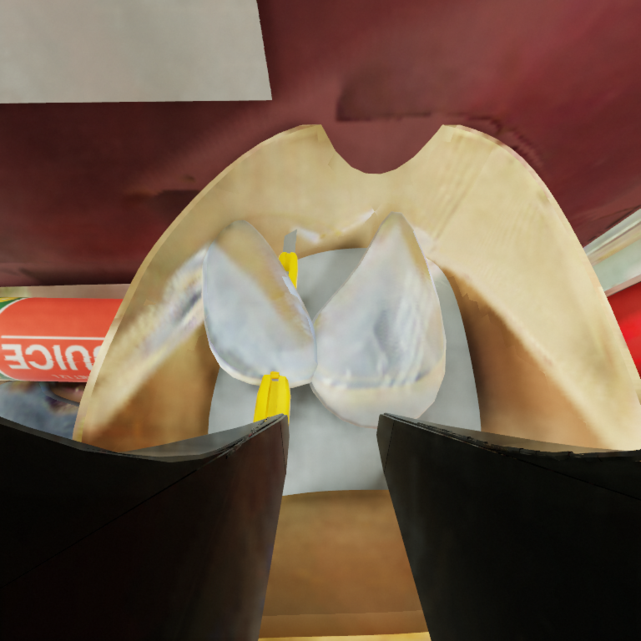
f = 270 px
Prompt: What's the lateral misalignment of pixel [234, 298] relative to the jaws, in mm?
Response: Around 58 millimeters left.

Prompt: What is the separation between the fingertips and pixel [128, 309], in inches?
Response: About 4.4 inches straight-line.

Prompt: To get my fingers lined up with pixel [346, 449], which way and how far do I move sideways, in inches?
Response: Something like 0.6 inches right.

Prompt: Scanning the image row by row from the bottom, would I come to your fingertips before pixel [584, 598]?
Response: No.

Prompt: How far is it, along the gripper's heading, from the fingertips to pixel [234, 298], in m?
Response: About 0.086 meters.

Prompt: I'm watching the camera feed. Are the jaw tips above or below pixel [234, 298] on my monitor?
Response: In the image, the jaw tips are below pixel [234, 298].

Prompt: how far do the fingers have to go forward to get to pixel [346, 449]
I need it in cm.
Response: 6.7 centimeters ahead.

